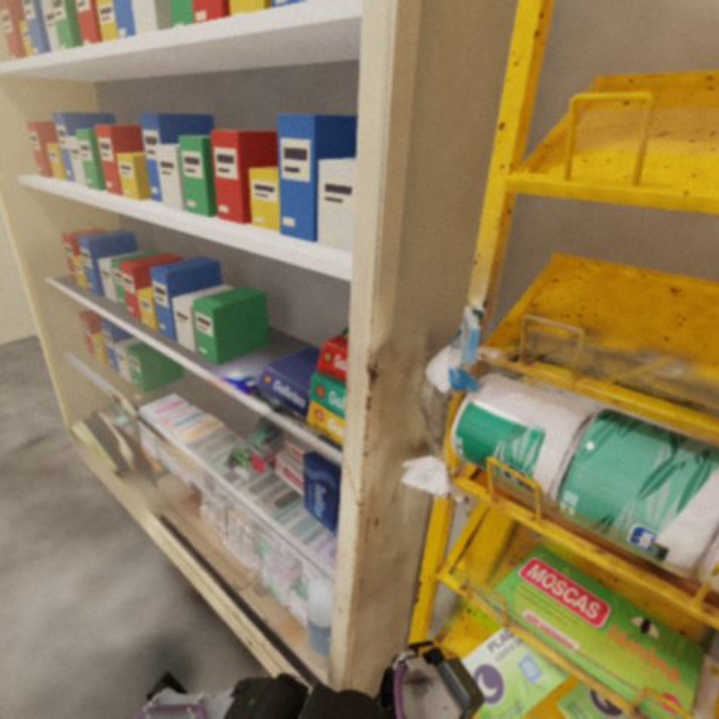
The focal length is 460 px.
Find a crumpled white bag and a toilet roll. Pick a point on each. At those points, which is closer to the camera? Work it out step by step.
Crumpled white bag: pixel (430, 475), depth ≈ 49.0 cm
Toilet roll: pixel (635, 495), depth ≈ 34.2 cm
Comparison: 34.2 < 49.0
Answer: toilet roll
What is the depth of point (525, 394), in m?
0.42
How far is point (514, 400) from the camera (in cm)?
41.8
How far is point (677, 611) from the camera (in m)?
0.46
